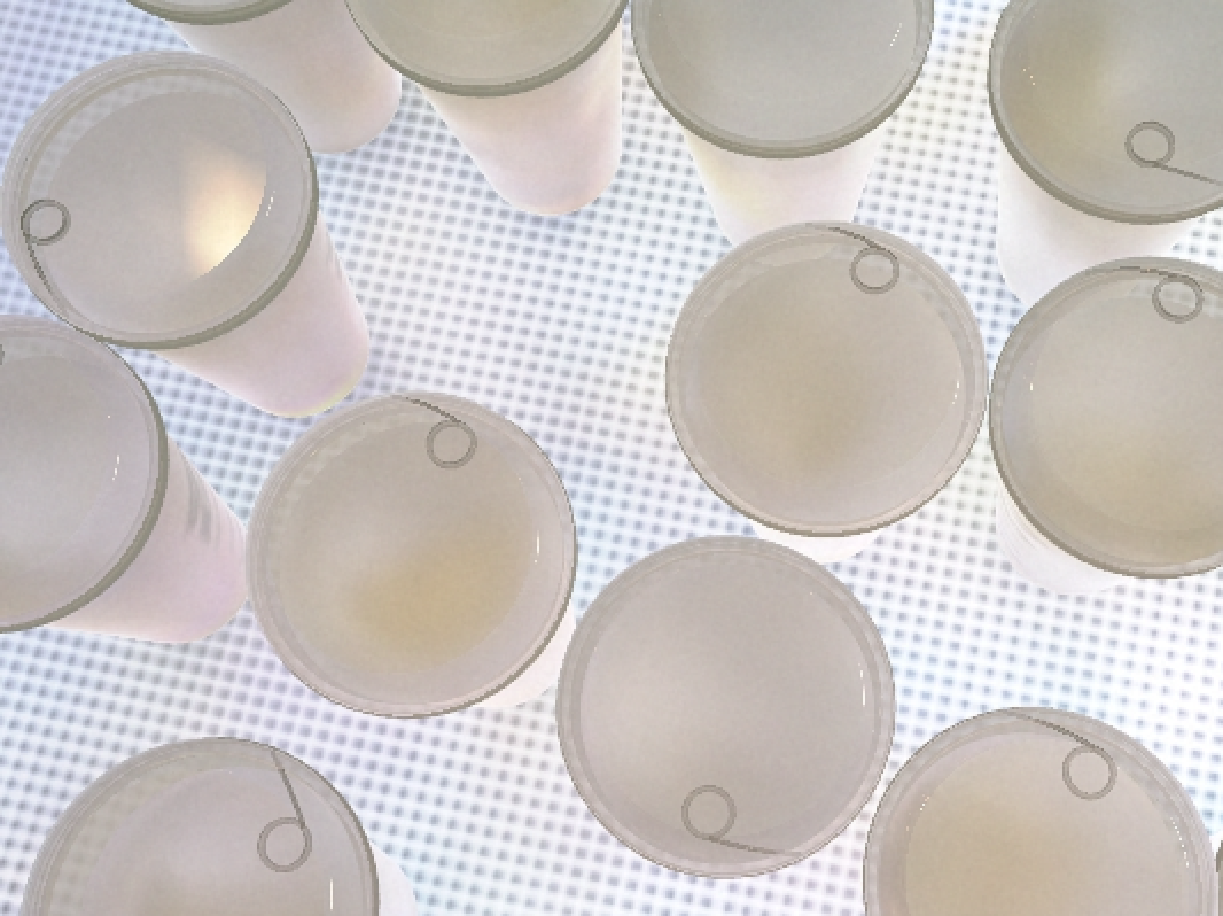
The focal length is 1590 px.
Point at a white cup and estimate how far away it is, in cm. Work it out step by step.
Pixel: (400, 545)
Edges: (243, 554), (577, 554)
Apparent size = 577 − 243 = 334 px
True size ≈ 9.2 cm
Distance = focal length × true size / apparent size = 1590 × 9.2 / 334 = 43.8 cm
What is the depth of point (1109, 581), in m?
0.514
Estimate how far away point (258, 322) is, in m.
0.489
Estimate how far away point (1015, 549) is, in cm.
54.8
